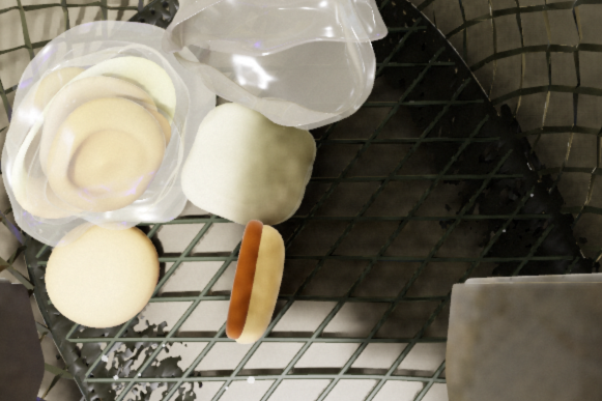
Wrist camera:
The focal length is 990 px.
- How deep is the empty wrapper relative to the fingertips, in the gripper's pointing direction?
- The empty wrapper: 0.117 m.
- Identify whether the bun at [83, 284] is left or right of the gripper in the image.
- Left.
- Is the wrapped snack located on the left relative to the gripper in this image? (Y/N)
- Y
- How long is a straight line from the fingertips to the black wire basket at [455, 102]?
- About 0.131 m from the black wire basket.
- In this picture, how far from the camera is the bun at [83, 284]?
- It's about 0.212 m away.
